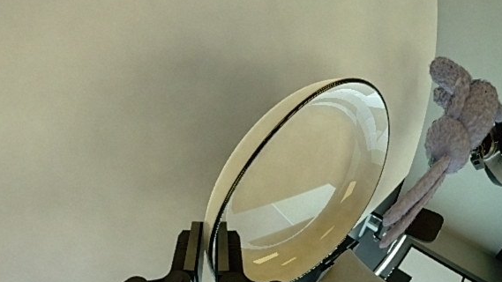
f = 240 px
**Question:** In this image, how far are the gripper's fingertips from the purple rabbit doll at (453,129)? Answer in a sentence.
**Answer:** The Euclidean distance from the gripper fingertips to the purple rabbit doll at (453,129) is 0.389 m.

